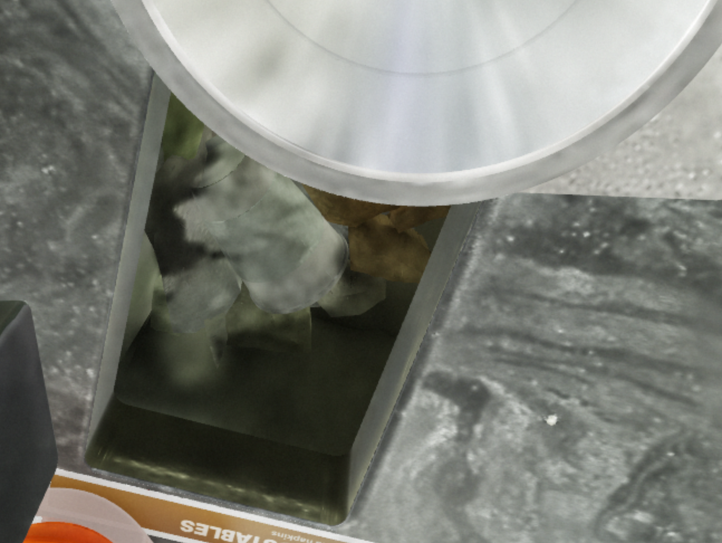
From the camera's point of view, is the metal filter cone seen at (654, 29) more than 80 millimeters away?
yes

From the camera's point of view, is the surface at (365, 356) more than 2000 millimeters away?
no

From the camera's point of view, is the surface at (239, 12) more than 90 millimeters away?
yes

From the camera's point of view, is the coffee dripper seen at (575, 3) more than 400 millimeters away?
no

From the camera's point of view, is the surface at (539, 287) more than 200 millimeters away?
yes

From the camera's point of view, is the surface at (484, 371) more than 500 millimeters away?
no

